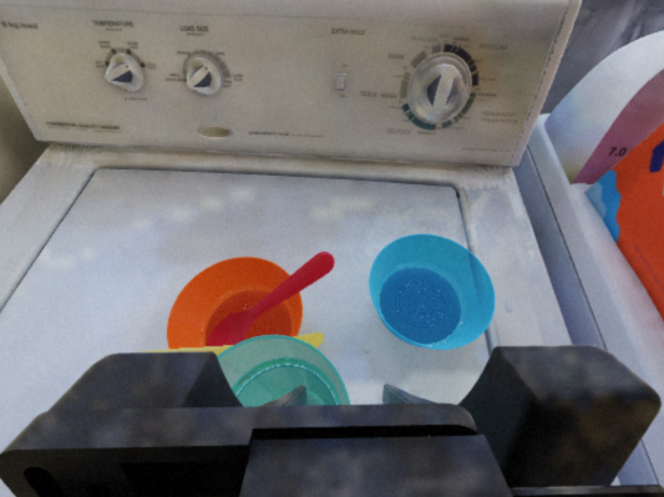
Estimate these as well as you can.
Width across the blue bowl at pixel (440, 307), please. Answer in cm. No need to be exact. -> 12 centimeters
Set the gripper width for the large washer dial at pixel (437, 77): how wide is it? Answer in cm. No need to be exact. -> 7 centimeters
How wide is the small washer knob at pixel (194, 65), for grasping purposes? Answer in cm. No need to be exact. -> 4 centimeters
